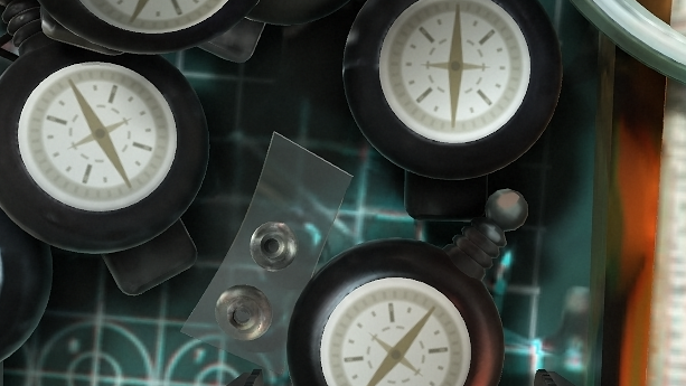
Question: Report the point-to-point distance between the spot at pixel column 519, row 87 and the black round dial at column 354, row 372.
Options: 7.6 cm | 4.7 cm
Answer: 4.7 cm

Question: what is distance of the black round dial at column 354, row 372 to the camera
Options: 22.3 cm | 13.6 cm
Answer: 13.6 cm

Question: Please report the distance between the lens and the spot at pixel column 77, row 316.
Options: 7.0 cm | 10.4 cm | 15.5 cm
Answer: 15.5 cm

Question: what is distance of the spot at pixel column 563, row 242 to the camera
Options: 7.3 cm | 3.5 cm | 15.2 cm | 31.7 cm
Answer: 15.2 cm

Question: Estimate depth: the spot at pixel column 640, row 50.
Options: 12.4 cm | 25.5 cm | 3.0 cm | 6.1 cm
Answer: 12.4 cm

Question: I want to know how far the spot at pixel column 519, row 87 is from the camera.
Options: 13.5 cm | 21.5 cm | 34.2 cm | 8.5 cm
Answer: 13.5 cm

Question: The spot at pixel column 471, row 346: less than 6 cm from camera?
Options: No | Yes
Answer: No

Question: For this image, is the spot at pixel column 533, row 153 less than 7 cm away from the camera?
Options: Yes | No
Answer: No

